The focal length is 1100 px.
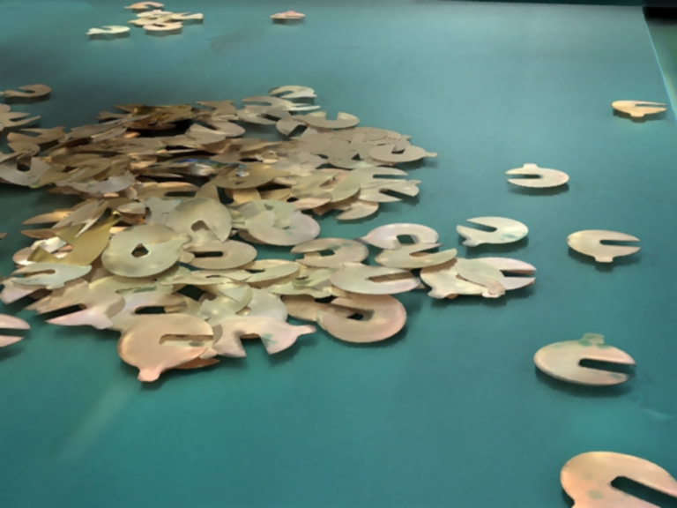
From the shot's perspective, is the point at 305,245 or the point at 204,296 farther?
the point at 305,245

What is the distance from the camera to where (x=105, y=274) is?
24.8 cm

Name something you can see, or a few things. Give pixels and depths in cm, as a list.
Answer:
- slotted disc (585, 481): 17.0 cm

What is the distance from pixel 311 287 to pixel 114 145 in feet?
0.39

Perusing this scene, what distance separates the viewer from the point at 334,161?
32.4cm

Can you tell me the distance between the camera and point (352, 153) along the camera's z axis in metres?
0.33

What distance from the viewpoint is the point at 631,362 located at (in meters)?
0.21

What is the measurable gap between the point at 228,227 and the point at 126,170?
5.2 centimetres

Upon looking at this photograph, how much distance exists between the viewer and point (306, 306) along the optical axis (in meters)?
0.23

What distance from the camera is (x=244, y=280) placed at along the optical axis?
23.9 cm

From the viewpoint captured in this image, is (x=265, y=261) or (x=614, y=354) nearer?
(x=614, y=354)

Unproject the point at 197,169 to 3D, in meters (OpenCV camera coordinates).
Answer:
(-0.040, -0.024, 0.309)

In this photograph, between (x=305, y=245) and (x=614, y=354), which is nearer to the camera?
(x=614, y=354)

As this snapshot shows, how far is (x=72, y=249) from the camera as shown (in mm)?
262

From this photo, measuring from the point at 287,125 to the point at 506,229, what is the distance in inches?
4.36

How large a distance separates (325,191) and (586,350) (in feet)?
0.34

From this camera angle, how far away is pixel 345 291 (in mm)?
234

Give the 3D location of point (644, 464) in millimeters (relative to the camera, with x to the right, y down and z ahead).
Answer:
(49, 33, 175)
